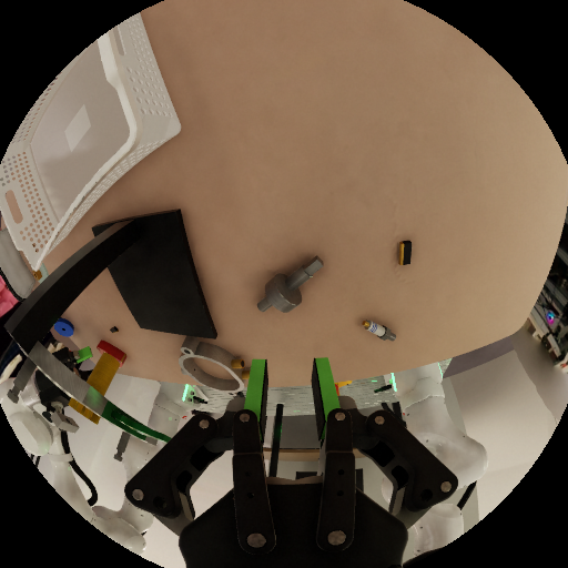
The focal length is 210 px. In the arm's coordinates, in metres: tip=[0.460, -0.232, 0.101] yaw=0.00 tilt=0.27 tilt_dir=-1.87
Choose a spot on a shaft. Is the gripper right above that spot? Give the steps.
Shaft: pixel (285, 287)
Going straight down, the gripper lands at: (295, 288)
Offset right in the image: about -0.010 m
Offset up in the image: about 0.004 m
Image right, in the arm's axes = (cos(yaw), sin(yaw)) = (cos(0.00), sin(0.00)) = (1.000, 0.000)
Image up, in the arm's axes = (-sin(yaw), cos(yaw)) = (0.000, 1.000)
Move = offset right * image right + offset up * image up = -0.010 * (1.000, 0.000) + 0.004 * (0.000, 1.000) = (-0.010, 0.004) m
Target = tip + move = (0.460, -0.232) + (-0.010, 0.004) = (0.450, -0.228) m
Length of the move = sqrt((-0.010)^2 + 0.004^2) = 0.011 m
Lined up (within 0.02 m)? 0.011 < 0.02, so yes
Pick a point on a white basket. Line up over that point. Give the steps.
White basket: pixel (117, 119)
Going straight down, the gripper lands at: (295, 288)
Offset right in the image: about -0.173 m
Offset up in the image: about 0.181 m
Image right, in the arm's axes = (cos(yaw), sin(yaw)) = (cos(0.00), sin(0.00)) = (1.000, 0.000)
Image up, in the arm's axes = (-sin(yaw), cos(yaw)) = (0.000, 1.000)
Move = offset right * image right + offset up * image up = -0.173 * (1.000, 0.000) + 0.181 * (0.000, 1.000) = (-0.173, 0.181) m
Target = tip + move = (0.460, -0.232) + (-0.173, 0.181) = (0.287, -0.051) m
Length of the move = sqrt((-0.173)^2 + 0.181^2) = 0.250 m
Lined up to begin with (within 0.02 m)? 0.250 >= 0.02, so no
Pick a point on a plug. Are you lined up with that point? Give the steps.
Plug: pixel (379, 331)
Going straight down, the gripper lands at: (295, 288)
Offset right in the image: about 0.104 m
Offset up in the image: about -0.061 m
Image right, in the arm's axes = (cos(yaw), sin(yaw)) = (cos(0.00), sin(0.00)) = (1.000, 0.000)
Image up, in the arm's axes = (-sin(yaw), cos(yaw)) = (0.000, 1.000)
Move = offset right * image right + offset up * image up = 0.104 * (1.000, 0.000) + (-0.061) * (0.000, 1.000) = (0.104, -0.061) m
Target = tip + move = (0.460, -0.232) + (0.104, -0.061) = (0.564, -0.293) m
Length of the move = sqrt(0.104^2 + (-0.061)^2) = 0.121 m
Lined up (within 0.02 m)? 0.121 >= 0.02, so no
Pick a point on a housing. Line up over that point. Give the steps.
Housing: pixel (202, 377)
Going straight down, the gripper lands at: (295, 288)
Offset right in the image: about -0.162 m
Offset up in the image: about -0.224 m
Image right, in the arm's axes = (cos(yaw), sin(yaw)) = (cos(0.00), sin(0.00)) = (1.000, 0.000)
Image up, in the arm's axes = (-sin(yaw), cos(yaw)) = (0.000, 1.000)
Move = offset right * image right + offset up * image up = -0.162 * (1.000, 0.000) + (-0.224) * (0.000, 1.000) = (-0.162, -0.224) m
Target = tip + move = (0.460, -0.232) + (-0.162, -0.224) = (0.298, -0.456) m
Length of the move = sqrt((-0.162)^2 + (-0.224)^2) = 0.276 m
Lined up to begin with (within 0.02 m)? 0.276 >= 0.02, so no
